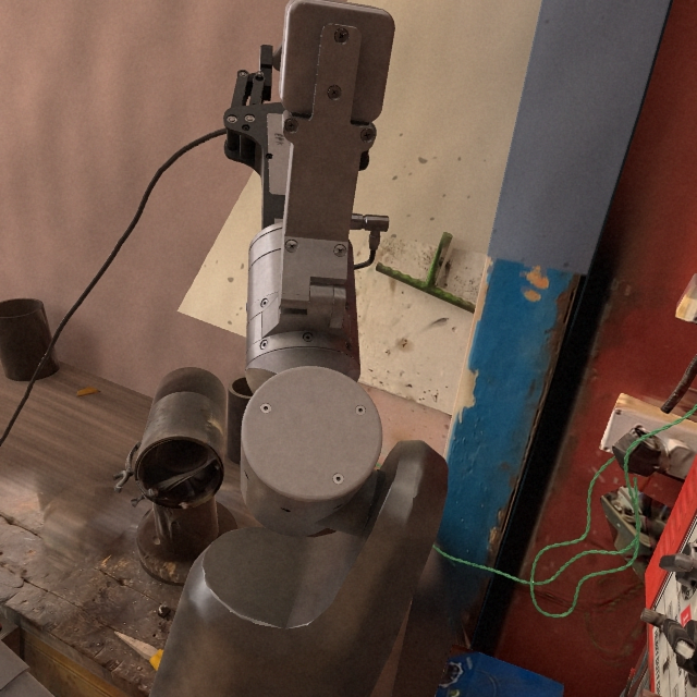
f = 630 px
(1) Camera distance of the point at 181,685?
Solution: 29.0 centimeters
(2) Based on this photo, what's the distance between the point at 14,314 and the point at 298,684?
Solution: 135.2 centimeters
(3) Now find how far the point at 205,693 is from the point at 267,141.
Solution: 28.5 centimeters
